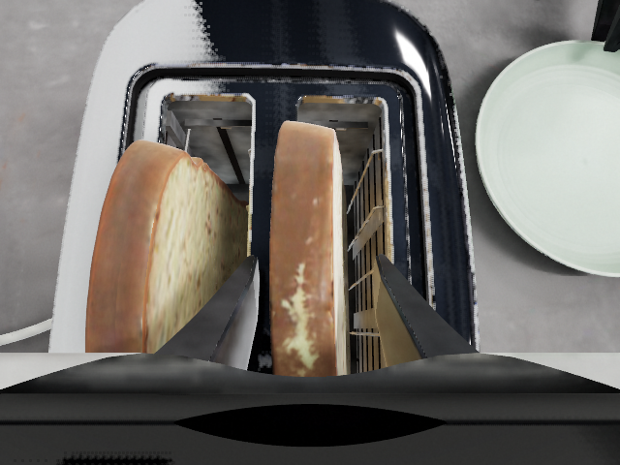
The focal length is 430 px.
Compute the depth difference, the white power cord near [46, 324] minus the bread slice near [318, 332].
18.1 centimeters

If you measured straight from the spot at [365, 245] to the bread slice near [318, 332] with a ruler, what would you get?
11.5 centimeters

How far back from the lens is the spot at [365, 245]?
22.5 centimeters

Range to the spot at [28, 283]?
32.8 centimeters

Need the farther of the spot at [112, 8] and the spot at [171, 113] from the camera.
The spot at [112, 8]

What's the range from the camera to the spot at [527, 257]?
34.2 centimeters

Is the camera more than 70 centimeters away from the spot at [572, 43]?
Nope

What distance is the spot at [601, 296] from the camera at?
33.7 centimeters

